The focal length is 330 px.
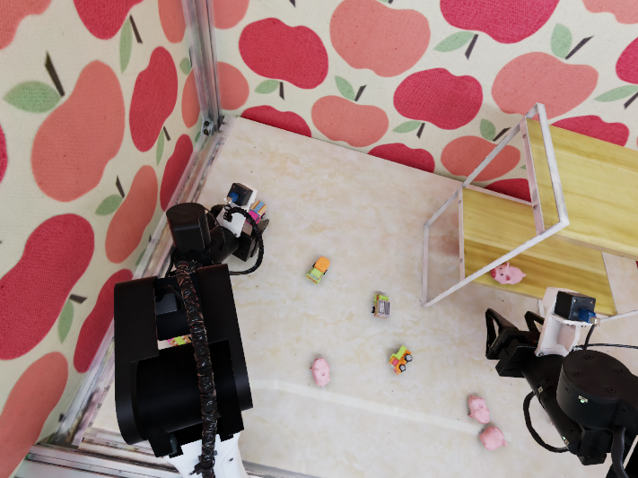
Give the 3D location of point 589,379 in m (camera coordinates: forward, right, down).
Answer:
(0.327, 0.272, 0.142)

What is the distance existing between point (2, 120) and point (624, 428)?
657mm

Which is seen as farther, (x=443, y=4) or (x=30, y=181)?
(x=443, y=4)

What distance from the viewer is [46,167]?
14.38 inches

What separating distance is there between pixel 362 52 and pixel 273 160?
0.30 metres

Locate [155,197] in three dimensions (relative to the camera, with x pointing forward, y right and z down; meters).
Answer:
(0.666, -0.332, -0.083)

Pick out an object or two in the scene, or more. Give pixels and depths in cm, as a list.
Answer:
- toy truck (385, 306): 63.9 cm
- small pink pig toy (494, 439): 57.6 cm

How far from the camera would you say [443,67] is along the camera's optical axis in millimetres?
657

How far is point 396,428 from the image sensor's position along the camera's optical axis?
0.58 metres

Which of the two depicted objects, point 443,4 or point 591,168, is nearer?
point 591,168

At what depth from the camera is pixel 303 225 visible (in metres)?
0.73

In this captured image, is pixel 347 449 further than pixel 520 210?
No

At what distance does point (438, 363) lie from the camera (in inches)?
25.38

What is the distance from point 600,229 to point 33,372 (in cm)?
76.5

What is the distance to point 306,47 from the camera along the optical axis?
2.188 ft

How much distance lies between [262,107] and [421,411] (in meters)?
0.75

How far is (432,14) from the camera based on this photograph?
0.58 meters

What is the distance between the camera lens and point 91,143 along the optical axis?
43.1 centimetres
